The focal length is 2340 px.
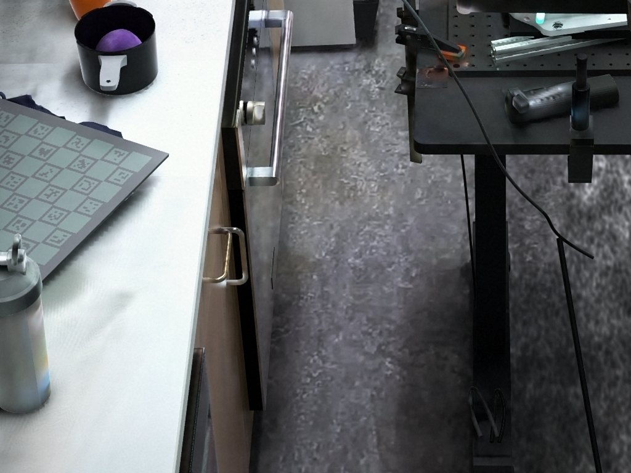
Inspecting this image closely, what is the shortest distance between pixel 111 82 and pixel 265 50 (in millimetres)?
764

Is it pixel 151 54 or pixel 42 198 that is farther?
pixel 151 54

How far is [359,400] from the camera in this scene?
4.029 m

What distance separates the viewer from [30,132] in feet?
10.170

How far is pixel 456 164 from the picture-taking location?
4.509m

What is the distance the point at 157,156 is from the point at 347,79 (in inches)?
66.15

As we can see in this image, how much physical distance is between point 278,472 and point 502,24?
87.5 cm

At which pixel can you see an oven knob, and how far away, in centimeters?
[251,113], 352.9 centimeters

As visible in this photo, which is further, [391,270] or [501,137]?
[391,270]

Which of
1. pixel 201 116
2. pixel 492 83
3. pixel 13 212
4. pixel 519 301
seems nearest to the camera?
pixel 13 212

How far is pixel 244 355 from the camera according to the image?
372.0cm

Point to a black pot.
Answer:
(137, 61)

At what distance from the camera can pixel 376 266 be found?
14.085 ft

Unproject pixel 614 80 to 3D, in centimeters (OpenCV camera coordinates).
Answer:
(43.5, -22.7, 340.0)

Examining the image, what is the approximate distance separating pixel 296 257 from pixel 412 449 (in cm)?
54.6

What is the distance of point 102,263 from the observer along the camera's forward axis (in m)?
2.991

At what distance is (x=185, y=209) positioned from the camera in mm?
3065

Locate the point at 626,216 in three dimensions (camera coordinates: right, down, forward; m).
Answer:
(0.582, -0.037, 4.365)

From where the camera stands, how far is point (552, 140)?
3.347m
